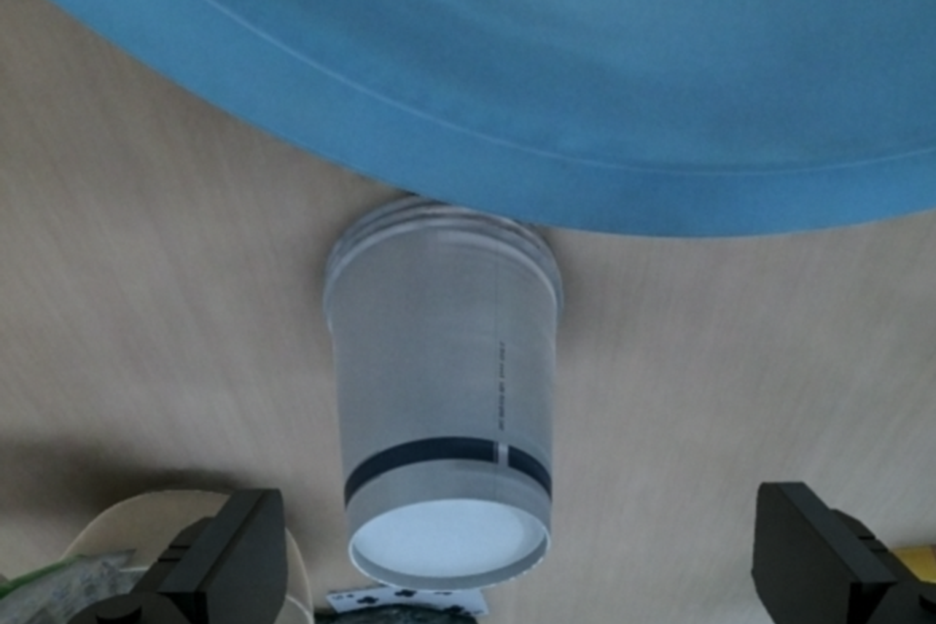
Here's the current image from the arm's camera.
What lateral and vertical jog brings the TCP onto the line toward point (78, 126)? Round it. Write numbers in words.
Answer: Left twelve centimetres; up eight centimetres.
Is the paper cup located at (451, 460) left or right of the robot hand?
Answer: Left.
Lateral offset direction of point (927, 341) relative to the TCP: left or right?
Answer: Right.
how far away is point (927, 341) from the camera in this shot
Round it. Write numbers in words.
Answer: Thirty-two centimetres.
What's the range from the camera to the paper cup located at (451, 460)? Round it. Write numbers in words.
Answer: Nineteen centimetres.
